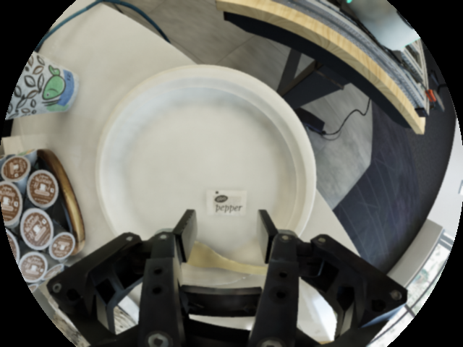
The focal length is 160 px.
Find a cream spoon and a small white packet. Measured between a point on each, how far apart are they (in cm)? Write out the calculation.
Cream spoon: at (198, 256), depth ≈ 16.1 cm
Small white packet: at (228, 207), depth ≈ 15.1 cm
Gap across the image ≈ 6.9 cm
Depth gap = 16.1 − 15.1 = 1.0 cm
Distance = √(gap across the image² + depth gap²) = √(6.9² + 1.0²) = 7.0 cm
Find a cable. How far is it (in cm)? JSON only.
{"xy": [162, 33], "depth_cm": 27.2}
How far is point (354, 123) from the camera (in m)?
0.957
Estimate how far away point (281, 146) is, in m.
0.135
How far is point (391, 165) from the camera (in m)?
1.023
